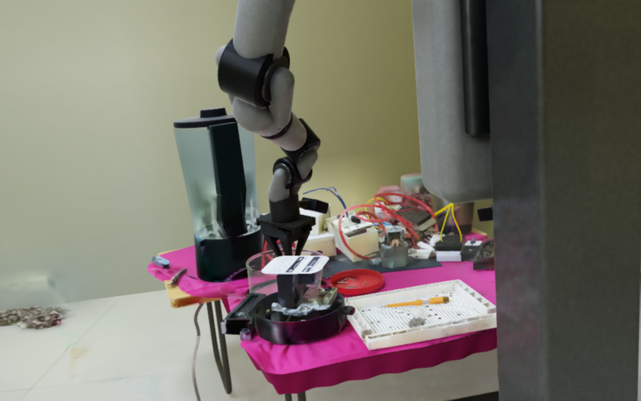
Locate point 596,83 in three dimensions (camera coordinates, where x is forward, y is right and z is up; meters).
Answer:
(0.517, 0.234, 0.099)

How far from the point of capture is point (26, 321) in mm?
1977

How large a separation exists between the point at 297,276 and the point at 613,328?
0.542 meters

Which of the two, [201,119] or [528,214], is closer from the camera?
[528,214]

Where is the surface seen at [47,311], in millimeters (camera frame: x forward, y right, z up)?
(2039, -914, -370)

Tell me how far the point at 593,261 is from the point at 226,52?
0.499 m

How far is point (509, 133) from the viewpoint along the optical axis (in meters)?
0.571

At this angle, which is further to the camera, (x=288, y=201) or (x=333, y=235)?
(x=333, y=235)

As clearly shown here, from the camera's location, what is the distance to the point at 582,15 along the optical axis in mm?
503

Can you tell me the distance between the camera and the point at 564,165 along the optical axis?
527 millimetres

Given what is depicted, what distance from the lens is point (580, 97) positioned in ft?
1.697

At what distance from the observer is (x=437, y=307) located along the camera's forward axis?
41.37 inches

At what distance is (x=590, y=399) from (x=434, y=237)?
822 millimetres

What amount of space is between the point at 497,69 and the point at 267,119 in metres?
0.368

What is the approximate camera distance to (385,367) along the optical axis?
0.935 meters

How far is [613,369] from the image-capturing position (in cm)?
58.0

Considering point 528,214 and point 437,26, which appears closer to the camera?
point 528,214
